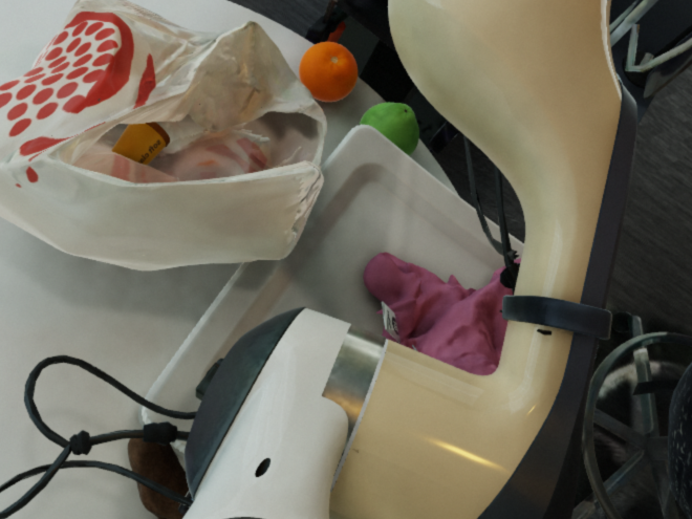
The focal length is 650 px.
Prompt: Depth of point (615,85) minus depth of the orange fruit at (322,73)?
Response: -483 mm

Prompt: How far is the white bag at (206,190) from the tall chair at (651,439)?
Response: 1422 mm

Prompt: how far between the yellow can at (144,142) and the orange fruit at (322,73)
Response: 235 mm

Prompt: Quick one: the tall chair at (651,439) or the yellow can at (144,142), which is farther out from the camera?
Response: the tall chair

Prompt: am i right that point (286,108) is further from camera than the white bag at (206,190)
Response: yes

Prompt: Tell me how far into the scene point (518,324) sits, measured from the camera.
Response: 324 mm

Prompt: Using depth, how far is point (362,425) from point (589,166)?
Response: 158 mm

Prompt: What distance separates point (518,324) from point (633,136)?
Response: 104 mm

